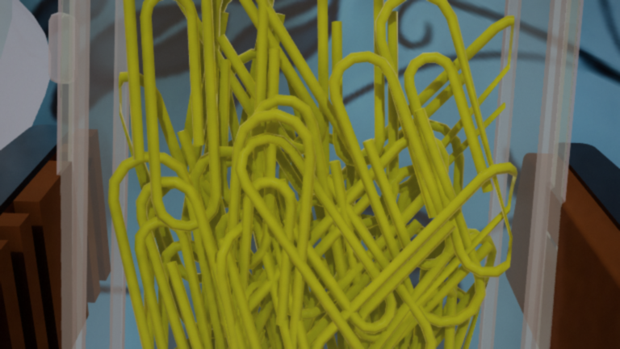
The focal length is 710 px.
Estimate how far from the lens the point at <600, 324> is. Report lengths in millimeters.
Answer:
Looks like 51 mm.
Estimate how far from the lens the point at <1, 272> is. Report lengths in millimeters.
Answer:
Looks like 48 mm.
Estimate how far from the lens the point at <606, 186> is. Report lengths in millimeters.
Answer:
Looks like 62 mm.
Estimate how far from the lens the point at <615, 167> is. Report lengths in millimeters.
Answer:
Looks like 66 mm.
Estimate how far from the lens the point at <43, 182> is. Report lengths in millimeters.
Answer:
Looks like 58 mm.
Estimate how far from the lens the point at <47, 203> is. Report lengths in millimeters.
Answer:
Looks like 56 mm.
